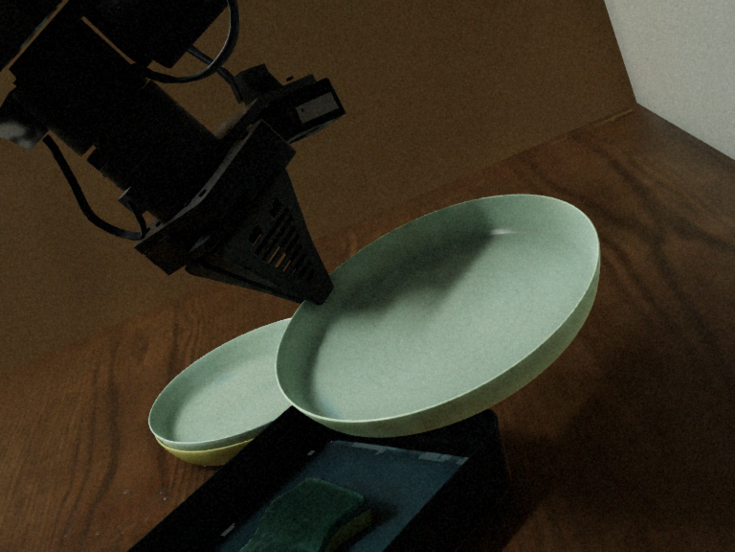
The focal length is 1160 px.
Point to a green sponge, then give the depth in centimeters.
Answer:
(283, 525), 70.5 centimeters

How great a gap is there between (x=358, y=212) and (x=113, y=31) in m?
0.666

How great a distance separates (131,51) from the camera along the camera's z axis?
0.604 meters

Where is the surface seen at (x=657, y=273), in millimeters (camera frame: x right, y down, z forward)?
(218, -2, 874)

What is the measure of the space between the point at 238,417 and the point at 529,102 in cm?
52.2

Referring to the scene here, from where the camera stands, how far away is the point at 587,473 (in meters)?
0.680

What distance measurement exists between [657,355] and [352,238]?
1.633 feet

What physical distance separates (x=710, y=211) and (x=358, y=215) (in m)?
0.427

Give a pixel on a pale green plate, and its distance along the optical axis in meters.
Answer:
[398,336], 0.630 meters

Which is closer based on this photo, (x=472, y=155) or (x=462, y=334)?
(x=462, y=334)

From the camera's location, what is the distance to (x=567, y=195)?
1.087 meters

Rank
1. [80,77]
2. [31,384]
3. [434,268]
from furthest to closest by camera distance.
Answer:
[31,384], [434,268], [80,77]

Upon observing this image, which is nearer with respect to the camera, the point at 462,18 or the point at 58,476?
the point at 58,476

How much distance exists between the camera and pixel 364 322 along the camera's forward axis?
659mm

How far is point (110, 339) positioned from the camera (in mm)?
1220

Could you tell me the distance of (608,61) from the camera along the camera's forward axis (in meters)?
1.232

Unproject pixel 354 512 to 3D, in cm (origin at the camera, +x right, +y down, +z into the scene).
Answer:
(-0.8, 14.0, 69.0)

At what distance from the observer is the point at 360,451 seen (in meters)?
0.785

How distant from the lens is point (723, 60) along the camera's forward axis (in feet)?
3.075
